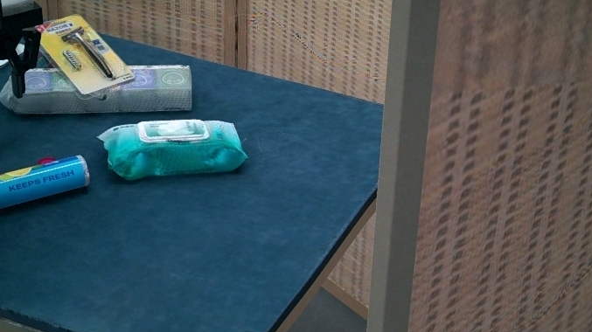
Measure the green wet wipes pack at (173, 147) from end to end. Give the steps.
Real size ~ 19.4 cm
Edges: (108, 153), (240, 141)
Size in the image = sqrt((240 - 108)**2 + (153 - 141)**2) = 133 px
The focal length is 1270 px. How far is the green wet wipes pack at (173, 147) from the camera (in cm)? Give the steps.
Distance from the camera = focal length * real size / size in the image = 1270 * 19.4 / 133 = 185.2 cm
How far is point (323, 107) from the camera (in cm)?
204.6
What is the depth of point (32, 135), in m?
1.932
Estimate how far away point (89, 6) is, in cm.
285.3
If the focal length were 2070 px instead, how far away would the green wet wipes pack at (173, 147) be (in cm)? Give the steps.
Distance from the camera = focal length * real size / size in the image = 2070 * 19.4 / 133 = 301.9 cm
